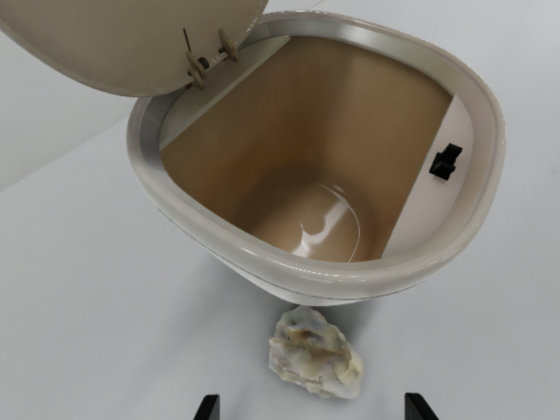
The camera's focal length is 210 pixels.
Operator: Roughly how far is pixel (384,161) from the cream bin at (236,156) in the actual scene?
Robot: Roughly 4.5 inches
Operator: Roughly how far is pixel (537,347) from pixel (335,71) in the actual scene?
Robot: Roughly 9.9 inches
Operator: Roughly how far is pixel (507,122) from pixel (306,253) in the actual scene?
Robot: Roughly 12.1 inches
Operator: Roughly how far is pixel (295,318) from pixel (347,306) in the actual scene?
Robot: Roughly 2.0 inches
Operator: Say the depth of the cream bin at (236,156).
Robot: Roughly 6.7 inches
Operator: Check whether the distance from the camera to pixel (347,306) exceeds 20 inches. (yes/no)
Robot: No
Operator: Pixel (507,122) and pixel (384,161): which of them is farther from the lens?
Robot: Pixel (507,122)
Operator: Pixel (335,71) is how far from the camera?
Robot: Roughly 5.3 inches
